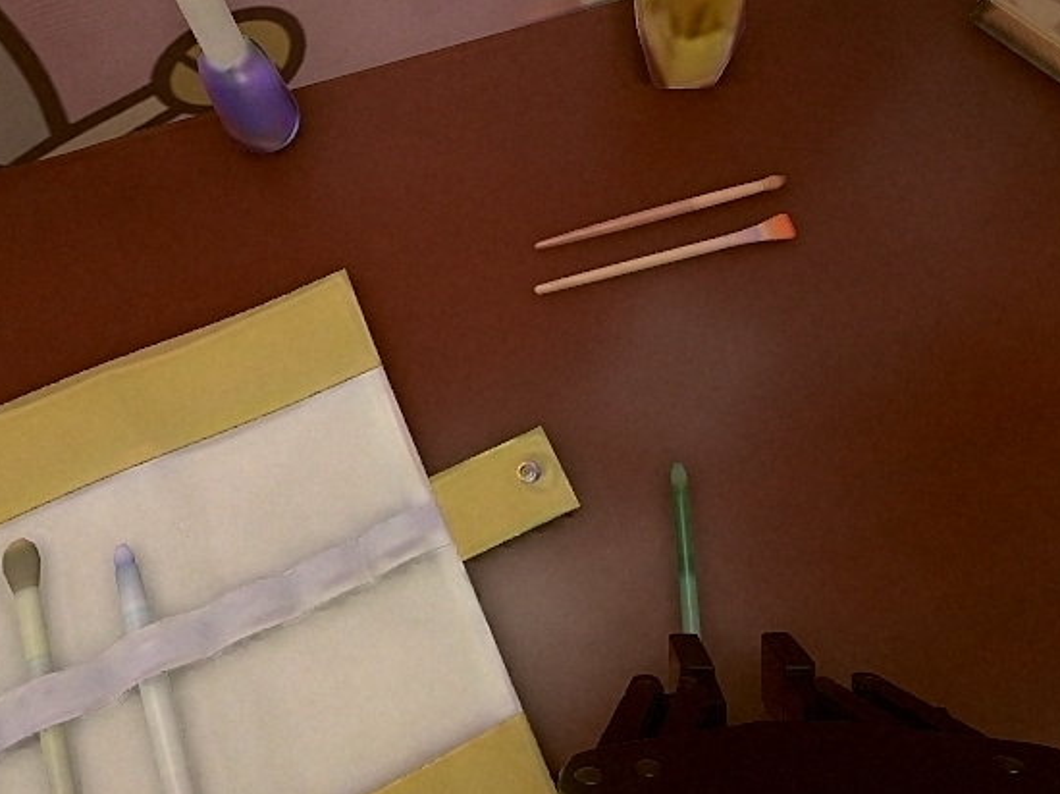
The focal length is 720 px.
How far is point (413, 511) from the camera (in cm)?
23.7
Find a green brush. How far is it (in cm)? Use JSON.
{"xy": [681, 482], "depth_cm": 24.5}
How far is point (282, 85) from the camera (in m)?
0.292
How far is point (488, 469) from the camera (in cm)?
24.7
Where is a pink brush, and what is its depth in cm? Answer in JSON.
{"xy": [671, 211], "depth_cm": 28.9}
